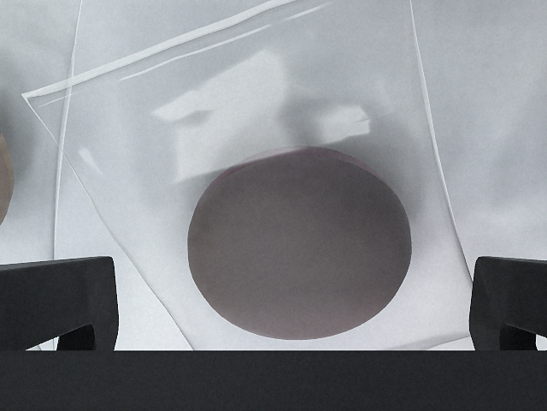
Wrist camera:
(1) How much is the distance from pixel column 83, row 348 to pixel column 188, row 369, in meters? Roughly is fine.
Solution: 0.07
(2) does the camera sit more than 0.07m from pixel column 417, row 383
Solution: No
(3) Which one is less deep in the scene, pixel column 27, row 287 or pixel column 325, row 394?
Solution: pixel column 325, row 394
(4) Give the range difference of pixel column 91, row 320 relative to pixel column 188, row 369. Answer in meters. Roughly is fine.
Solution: 0.07
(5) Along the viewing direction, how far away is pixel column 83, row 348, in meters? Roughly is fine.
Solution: 0.10
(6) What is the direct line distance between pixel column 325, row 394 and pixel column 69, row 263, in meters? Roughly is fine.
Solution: 0.07
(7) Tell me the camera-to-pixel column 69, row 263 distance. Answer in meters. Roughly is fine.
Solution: 0.09
